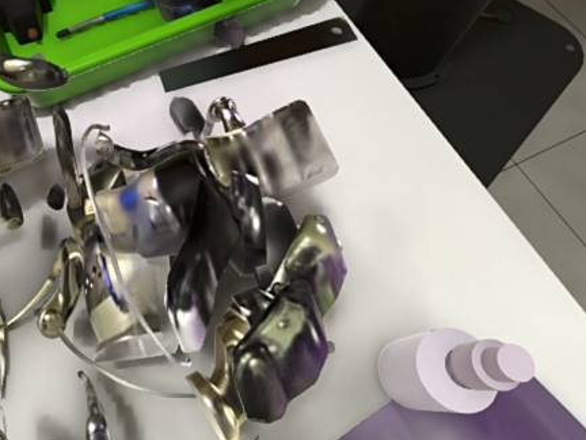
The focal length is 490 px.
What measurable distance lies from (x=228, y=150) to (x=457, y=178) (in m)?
0.212

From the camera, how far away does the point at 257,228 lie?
241mm

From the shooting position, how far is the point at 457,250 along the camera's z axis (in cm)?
37.7

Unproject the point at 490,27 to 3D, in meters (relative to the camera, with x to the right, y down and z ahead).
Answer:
(0.320, -0.338, 0.918)

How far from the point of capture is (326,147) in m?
0.256

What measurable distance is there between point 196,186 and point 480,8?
2.029 ft

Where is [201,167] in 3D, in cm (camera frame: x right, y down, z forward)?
(-4.7, -2.7, 24.3)

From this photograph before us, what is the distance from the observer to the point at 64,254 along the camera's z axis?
268 mm

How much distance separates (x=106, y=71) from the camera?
34.7 centimetres

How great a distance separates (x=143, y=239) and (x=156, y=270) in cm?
3.7

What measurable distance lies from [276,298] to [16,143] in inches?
6.67

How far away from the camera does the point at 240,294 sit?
9.51 inches

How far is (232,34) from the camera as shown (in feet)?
1.237

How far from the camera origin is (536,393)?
0.356m
